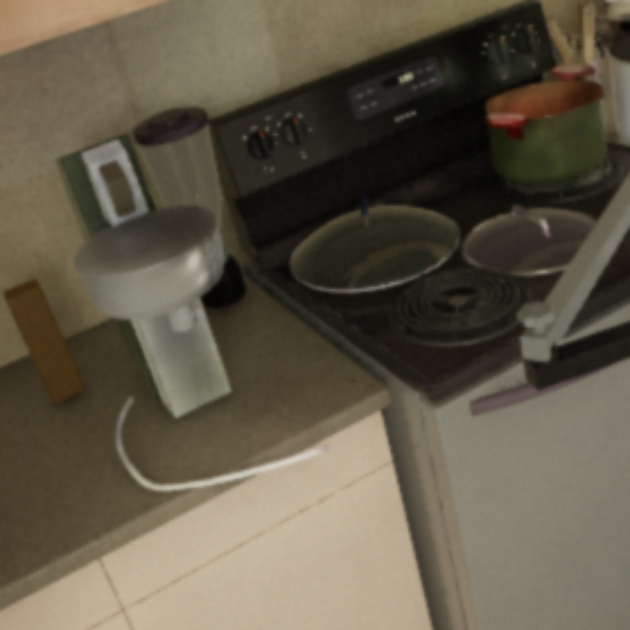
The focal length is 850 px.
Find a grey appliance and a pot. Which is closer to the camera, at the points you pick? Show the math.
Grey appliance: pixel (125, 247), depth ~ 121.0 cm
Pot: pixel (540, 138), depth ~ 159.0 cm
Depths: 121.0 < 159.0
Answer: grey appliance
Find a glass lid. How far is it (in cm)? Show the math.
Pixel: (430, 235)
Edge pixels: (302, 242), (458, 242)
Span in the image = 458 - 302 = 156 px
Physical span ~ 28.8 cm
Depth = focal length * physical span / span in the image = 850 * 28.8 / 156 = 156.9 cm
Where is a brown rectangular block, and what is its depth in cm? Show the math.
Pixel: (50, 355)
Edge pixels: (19, 284), (69, 397)
Span in the image = sqrt((69 - 19)**2 + (397 - 284)**2) = 124 px
Physical span ~ 20.9 cm
Depth = focal length * physical span / span in the image = 850 * 20.9 / 124 = 143.3 cm
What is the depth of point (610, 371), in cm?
133.2
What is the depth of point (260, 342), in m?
1.474
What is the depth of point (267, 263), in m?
1.630
